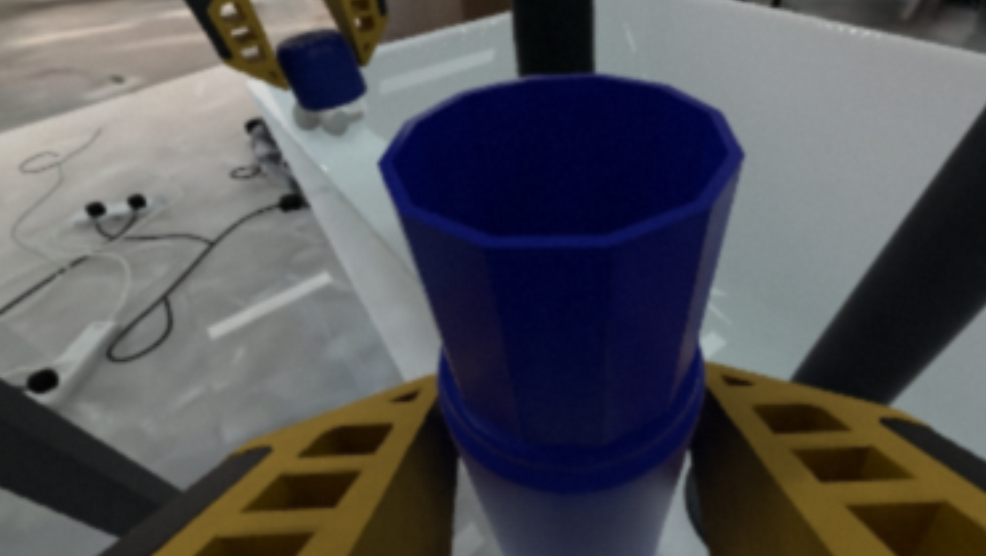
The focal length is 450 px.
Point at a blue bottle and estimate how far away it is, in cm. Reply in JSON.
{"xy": [593, 301], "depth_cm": 3.9}
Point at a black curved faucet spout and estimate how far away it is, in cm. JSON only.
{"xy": [982, 208], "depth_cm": 9.3}
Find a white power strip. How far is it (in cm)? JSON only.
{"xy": [57, 381], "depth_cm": 86.9}
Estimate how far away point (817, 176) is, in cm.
74.0
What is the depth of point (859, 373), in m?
0.122
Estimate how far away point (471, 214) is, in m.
0.068
